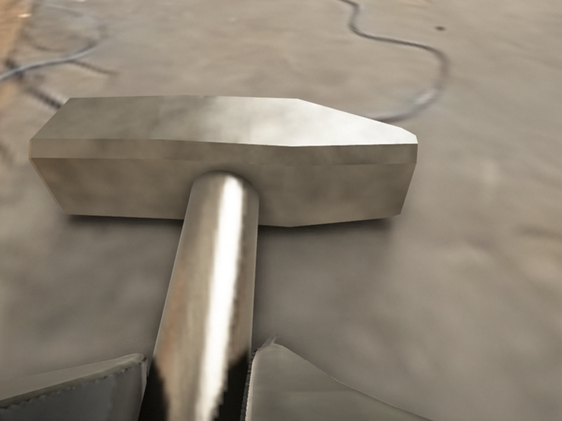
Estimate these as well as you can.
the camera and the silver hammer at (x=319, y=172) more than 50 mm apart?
Yes

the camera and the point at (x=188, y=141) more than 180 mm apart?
No

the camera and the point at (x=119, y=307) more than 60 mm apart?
Yes

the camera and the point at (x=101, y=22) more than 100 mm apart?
Yes

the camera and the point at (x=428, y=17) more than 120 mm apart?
Yes

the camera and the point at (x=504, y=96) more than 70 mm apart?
Yes

